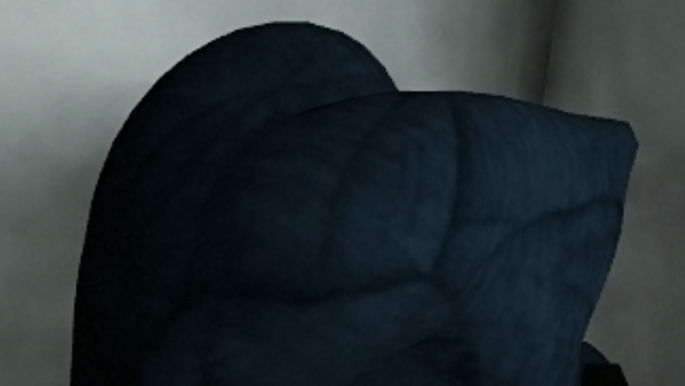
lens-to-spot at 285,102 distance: 0.132 m
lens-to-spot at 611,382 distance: 0.155 m
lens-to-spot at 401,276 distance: 0.116 m
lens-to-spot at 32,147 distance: 0.256 m
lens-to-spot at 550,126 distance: 0.151 m
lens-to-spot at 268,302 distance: 0.109 m
